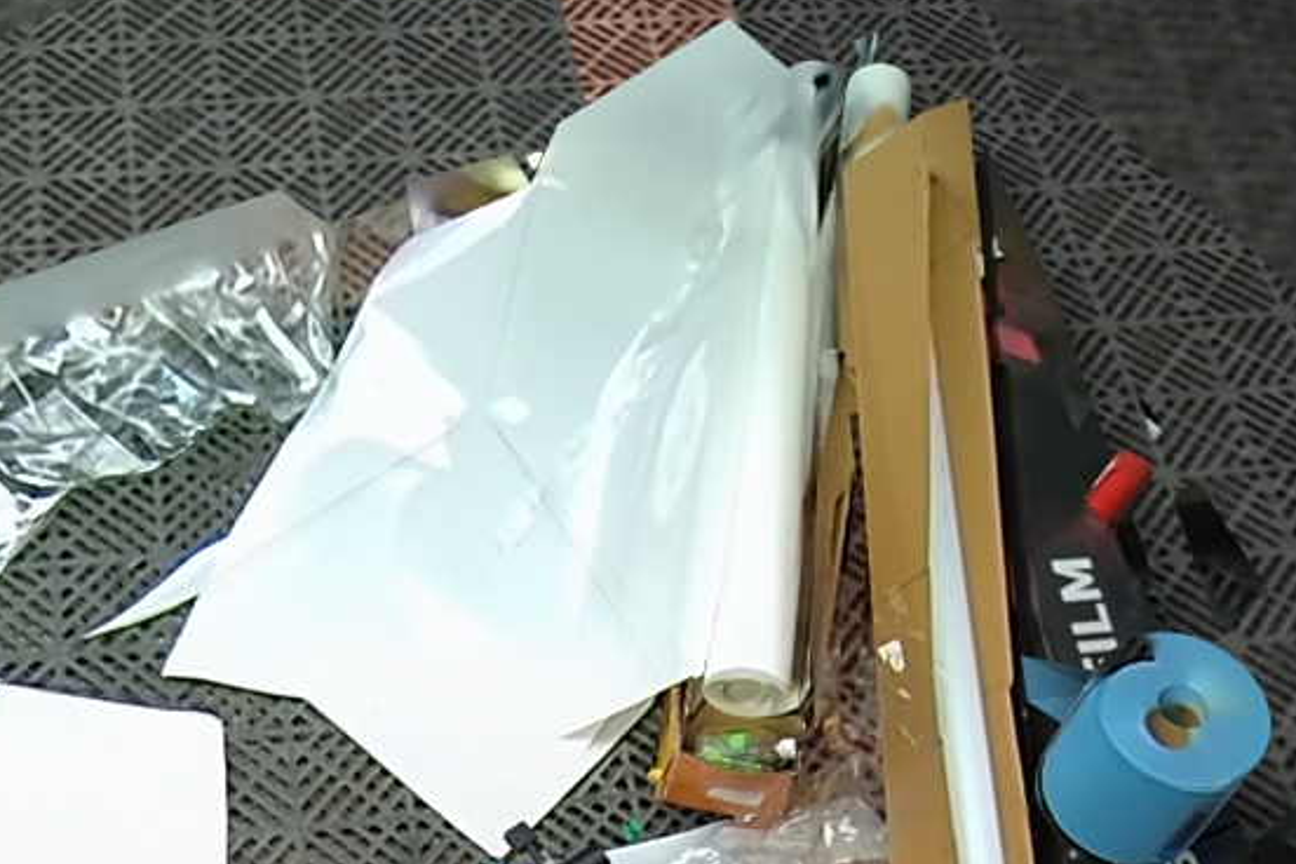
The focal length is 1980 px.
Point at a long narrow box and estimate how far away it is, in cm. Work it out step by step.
Location: (968, 675)
Opposite edges: (868, 545), (1009, 535)
Size in pixels = sqrt((1009 - 868)^2 + (545 - 535)^2) = 141 px
Actual size ≈ 25.2 cm
Distance from the camera = focal length * actual size / size in pixels = 1980 * 25.2 / 141 = 353.9 cm
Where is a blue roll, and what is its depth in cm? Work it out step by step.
Location: (1142, 778)
Opposite edges: (1069, 844), (1227, 655)
Size in pixels = sqrt((1227 - 1069)^2 + (844 - 655)^2) = 246 px
Actual size ≈ 39.6 cm
Distance from the camera = focal length * actual size / size in pixels = 1980 * 39.6 / 246 = 318.7 cm
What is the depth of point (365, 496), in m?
3.677
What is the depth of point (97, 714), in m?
3.485
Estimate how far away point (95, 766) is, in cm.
343.1
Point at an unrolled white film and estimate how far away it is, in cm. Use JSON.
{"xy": [564, 480], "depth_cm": 360.1}
